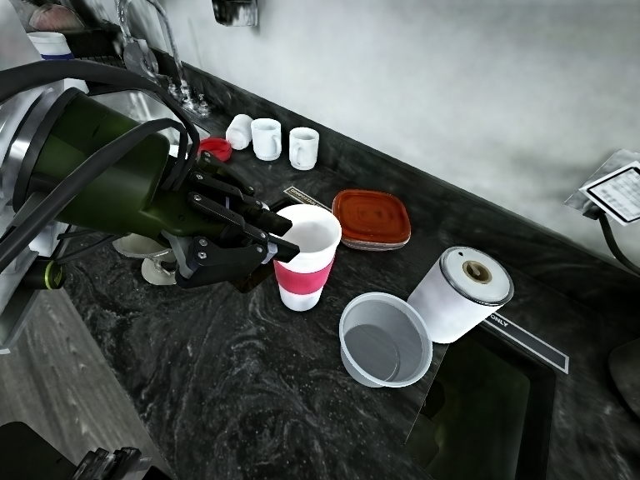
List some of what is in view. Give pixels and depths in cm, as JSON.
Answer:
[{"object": "translucent plastic tub", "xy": [376, 342], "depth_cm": 36.9}, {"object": "tap spout", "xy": [169, 35], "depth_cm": 74.0}, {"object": "white mug", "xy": [307, 148], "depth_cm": 62.4}]

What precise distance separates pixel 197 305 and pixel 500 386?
0.76 m

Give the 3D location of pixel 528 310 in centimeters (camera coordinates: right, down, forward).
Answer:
(38.0, 12.8, 44.0)

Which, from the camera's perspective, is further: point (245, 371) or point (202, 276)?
point (245, 371)

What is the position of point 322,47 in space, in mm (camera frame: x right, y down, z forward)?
(5, -438, 550)

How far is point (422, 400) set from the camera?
12.84 inches

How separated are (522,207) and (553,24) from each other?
0.28 meters

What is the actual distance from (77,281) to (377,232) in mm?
515

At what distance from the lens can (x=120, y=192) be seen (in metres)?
0.13

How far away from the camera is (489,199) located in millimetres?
492

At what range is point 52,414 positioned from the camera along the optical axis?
924 mm

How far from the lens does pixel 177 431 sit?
280 millimetres

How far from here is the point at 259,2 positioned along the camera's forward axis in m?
0.59

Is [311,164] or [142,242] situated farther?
[311,164]

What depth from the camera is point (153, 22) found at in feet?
3.00

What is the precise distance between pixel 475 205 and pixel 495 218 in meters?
0.04

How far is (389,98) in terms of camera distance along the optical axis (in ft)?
1.69

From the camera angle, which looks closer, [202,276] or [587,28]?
[202,276]
